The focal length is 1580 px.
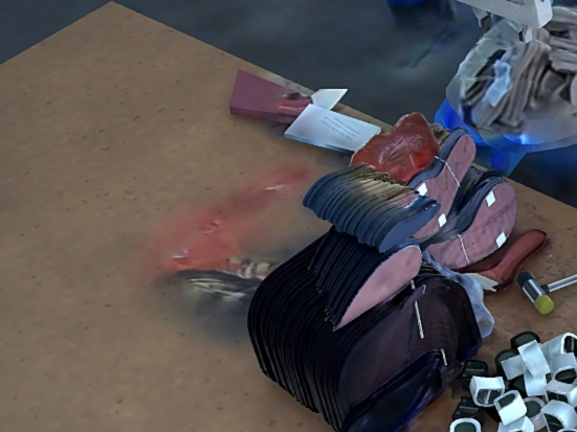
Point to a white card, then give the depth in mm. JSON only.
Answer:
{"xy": [306, 129], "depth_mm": 3086}

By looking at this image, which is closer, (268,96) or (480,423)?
(480,423)

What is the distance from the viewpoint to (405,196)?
243.8cm

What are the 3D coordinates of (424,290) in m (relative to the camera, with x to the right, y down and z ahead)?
(0.206, 0.112, 2.394)

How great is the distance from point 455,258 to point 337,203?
0.336m

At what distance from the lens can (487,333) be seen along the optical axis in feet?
8.386

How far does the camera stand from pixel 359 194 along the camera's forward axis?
2440mm

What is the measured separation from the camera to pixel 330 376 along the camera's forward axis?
7.701ft

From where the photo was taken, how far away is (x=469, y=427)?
237.3 centimetres

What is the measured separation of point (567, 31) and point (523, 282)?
1.567 meters

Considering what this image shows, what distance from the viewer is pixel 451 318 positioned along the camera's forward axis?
2.464 metres

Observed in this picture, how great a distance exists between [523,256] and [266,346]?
0.503 m

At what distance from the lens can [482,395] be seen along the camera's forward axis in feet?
7.871

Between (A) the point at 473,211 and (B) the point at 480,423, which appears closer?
(B) the point at 480,423

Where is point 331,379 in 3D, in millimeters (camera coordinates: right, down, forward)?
(64, 242, 2346)

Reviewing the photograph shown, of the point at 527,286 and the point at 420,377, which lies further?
the point at 527,286

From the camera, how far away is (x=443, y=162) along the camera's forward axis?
2689 millimetres

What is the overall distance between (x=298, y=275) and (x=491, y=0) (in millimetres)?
605
